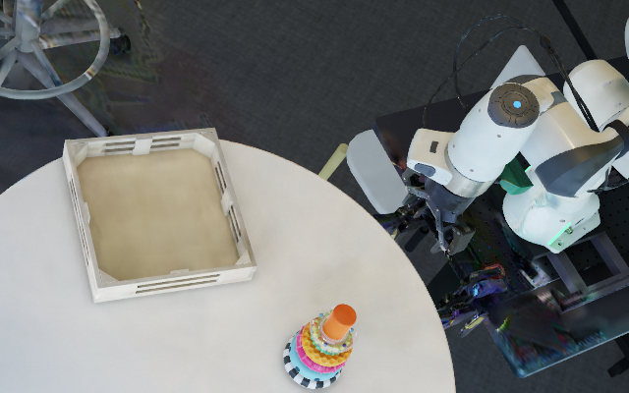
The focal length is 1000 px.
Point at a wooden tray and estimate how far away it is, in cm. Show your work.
Position in the image: (169, 219)
Endpoints: (76, 221), (236, 198)
Span in the image = sqrt((236 - 76)^2 + (221 - 198)^2) = 162 px
Physical span ≈ 28.7 cm
Distance from the camera = focal length * physical span / span in the image = 1000 * 28.7 / 162 = 177.2 cm
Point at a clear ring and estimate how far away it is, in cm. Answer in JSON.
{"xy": [333, 344], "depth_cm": 161.4}
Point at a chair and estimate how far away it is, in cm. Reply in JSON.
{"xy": [16, 49], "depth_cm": 301.3}
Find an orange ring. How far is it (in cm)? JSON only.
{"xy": [318, 356], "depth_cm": 165.0}
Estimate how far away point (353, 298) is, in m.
1.849
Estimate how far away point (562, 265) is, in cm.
205.2
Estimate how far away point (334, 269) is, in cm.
187.1
